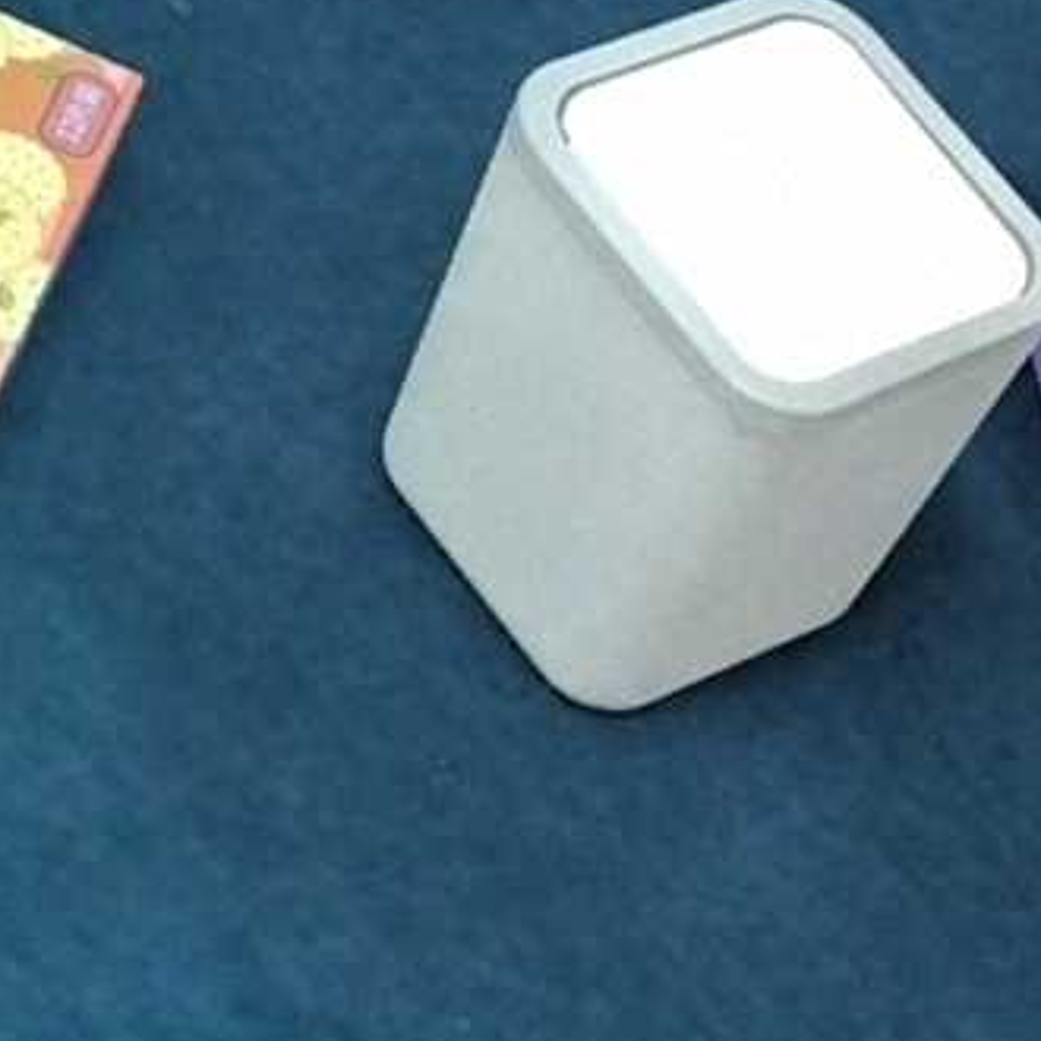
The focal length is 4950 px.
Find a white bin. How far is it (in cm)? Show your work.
Pixel: (742, 332)
Edge pixels: (494, 611), (895, 54)
Span in the image = √((895 − 494)² + (611 − 54)²) = 686 px
Real span ≈ 21.4 cm
Distance from the camera = focal length × real span ÷ span in the image = 4950 × 21.4 ÷ 686 = 154.4 cm
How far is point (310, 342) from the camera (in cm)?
160.2
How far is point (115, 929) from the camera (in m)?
1.43
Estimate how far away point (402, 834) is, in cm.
149.5
